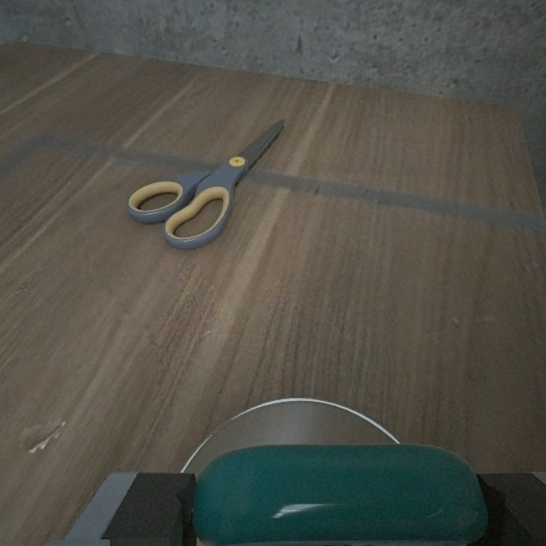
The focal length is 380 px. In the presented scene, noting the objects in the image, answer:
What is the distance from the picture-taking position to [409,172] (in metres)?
0.35

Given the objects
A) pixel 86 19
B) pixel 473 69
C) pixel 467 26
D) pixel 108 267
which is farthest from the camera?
pixel 86 19

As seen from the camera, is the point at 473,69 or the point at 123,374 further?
the point at 473,69

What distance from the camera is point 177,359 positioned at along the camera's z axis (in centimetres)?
22.6

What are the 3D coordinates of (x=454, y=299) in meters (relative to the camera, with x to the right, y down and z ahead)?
(0.123, 0.018, 0.256)

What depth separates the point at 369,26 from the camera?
1.373 feet

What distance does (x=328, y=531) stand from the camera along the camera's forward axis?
52mm

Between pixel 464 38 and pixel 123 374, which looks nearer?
pixel 123 374

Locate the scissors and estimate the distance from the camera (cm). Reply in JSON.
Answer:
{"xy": [207, 183], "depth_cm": 31.9}

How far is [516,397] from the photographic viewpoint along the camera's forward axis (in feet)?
0.69

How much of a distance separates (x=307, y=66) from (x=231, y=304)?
36.0cm

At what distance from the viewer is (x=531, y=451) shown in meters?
0.19

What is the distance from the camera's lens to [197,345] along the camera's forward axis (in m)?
0.23

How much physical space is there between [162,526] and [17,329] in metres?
0.24

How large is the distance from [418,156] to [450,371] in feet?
0.75

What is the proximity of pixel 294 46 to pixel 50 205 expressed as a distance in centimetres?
33.5

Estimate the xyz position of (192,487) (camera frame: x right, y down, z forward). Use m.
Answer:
(-0.014, 0.038, 0.066)

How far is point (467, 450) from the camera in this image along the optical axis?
19.3 cm
